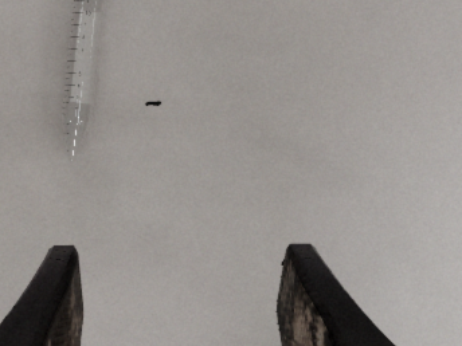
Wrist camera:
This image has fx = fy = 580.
- Tell me whether the surface at <449, 297> sits left of the fingers. (yes/no)
- No.
- What's the approach distance from the fingertips to the surface at <449, 297> (mm)? Use a full sentence.
- Depth-wise, along the approach, the surface at <449, 297> lies in front of the fingers by 117 millimeters.
